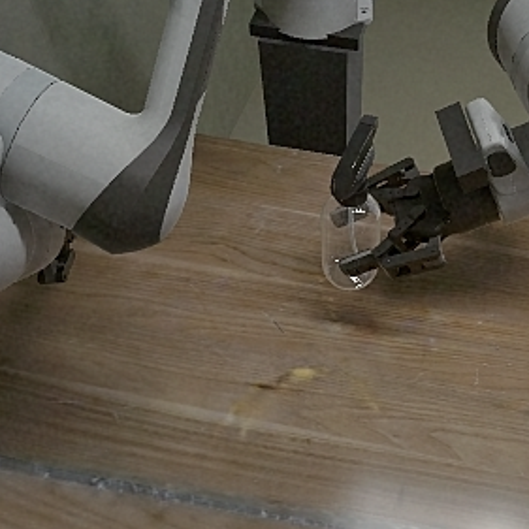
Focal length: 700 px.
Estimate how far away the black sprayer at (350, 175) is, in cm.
66.0
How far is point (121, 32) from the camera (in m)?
1.479
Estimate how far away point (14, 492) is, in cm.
64.3
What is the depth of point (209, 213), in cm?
85.6
